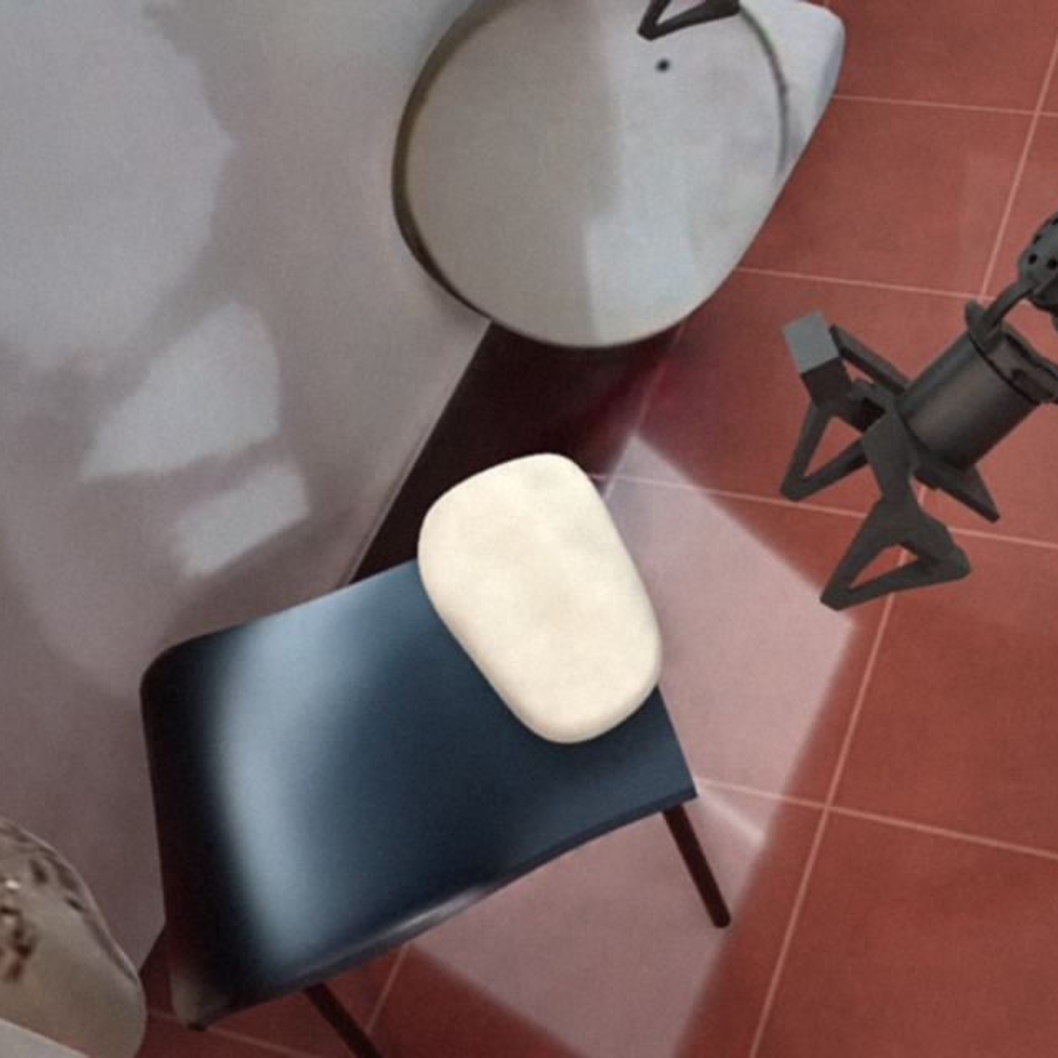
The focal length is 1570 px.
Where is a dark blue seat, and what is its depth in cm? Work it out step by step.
Position in the image: (280, 809)
Opposite edges: (162, 892), (667, 712)
Size in the image = sqrt((667 - 162)^2 + (892 - 712)^2) = 536 px
True size ≈ 47.3 cm
Distance from the camera = focal length * true size / size in the image = 1570 * 47.3 / 536 = 138.5 cm
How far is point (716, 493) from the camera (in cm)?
204.1
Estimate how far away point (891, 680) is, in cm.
183.5
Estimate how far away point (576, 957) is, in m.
1.677
